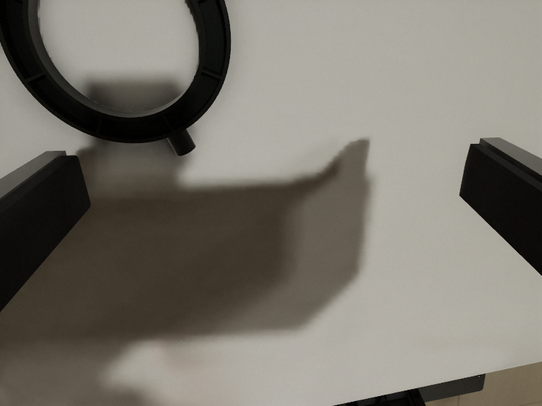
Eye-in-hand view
In the real scene, the point at (5, 13) and the point at (522, 237) are separated by 0.130m, point to point.
The front-to-back separation from the point at (8, 189) back to the point at (205, 48) is 0.043m.
From the viewpoint of this photo, the point at (24, 56) is 0.107m away.
The distance between the lens and the point at (507, 189) is 0.068m.
The direct distance between the point at (8, 189) and the point at (205, 48) works out to 0.064m.
